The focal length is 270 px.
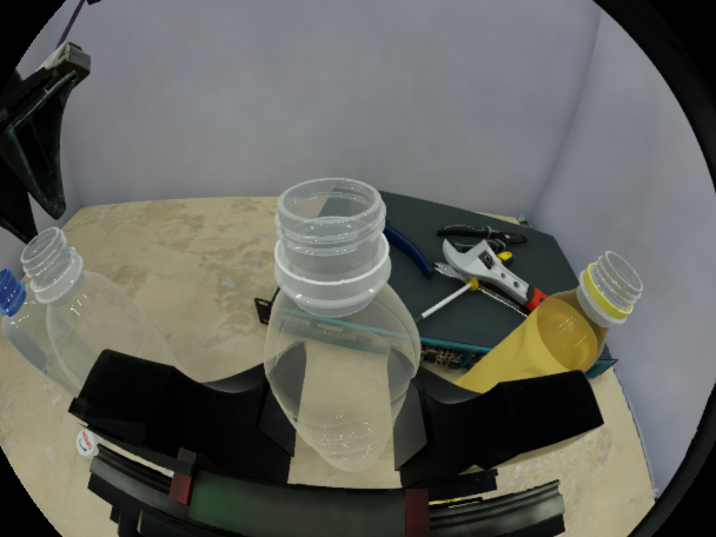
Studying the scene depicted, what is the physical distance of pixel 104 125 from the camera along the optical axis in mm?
346

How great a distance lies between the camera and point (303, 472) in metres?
0.186

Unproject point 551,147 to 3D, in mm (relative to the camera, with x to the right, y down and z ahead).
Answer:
(432, -270, 462)

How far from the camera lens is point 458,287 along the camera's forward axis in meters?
0.310

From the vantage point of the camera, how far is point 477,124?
44.0cm

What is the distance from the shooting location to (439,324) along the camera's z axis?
0.268m

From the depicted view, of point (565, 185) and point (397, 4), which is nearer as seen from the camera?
point (397, 4)

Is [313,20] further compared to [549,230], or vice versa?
[549,230]

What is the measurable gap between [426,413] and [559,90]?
0.642 m

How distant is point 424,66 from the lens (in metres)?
0.367

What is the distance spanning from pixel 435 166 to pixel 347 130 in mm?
186

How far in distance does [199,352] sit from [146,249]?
24.1 centimetres

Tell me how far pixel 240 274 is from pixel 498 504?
0.368 meters

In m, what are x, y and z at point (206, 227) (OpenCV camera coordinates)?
(-0.257, -0.069, 0.413)

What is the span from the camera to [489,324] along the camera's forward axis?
10.77 inches

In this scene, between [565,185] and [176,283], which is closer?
[176,283]

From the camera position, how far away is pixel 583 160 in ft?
1.329
